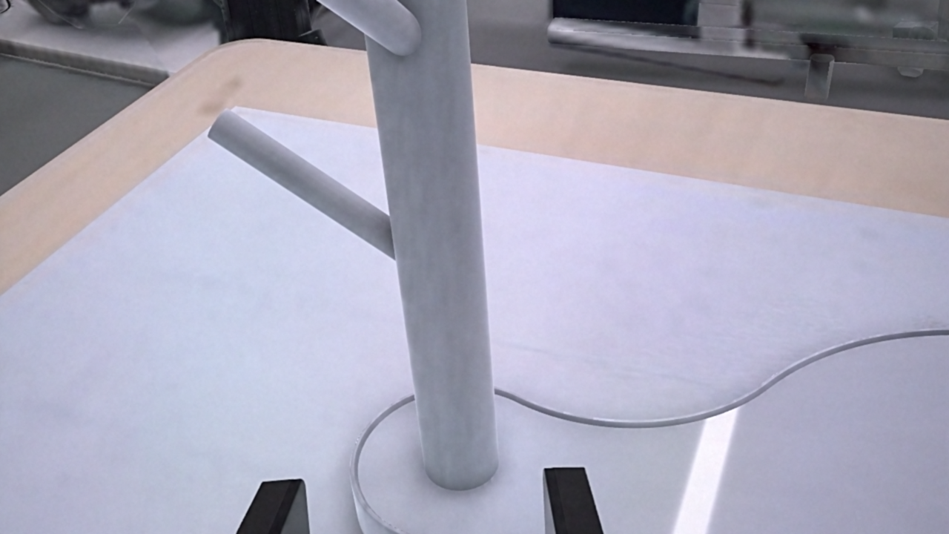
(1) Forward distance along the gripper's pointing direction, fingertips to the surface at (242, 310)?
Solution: 18.0cm.
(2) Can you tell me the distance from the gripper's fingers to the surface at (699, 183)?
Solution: 26.0cm.
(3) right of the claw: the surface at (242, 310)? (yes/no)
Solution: No.
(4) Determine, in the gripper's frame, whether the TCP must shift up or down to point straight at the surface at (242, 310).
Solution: Down.
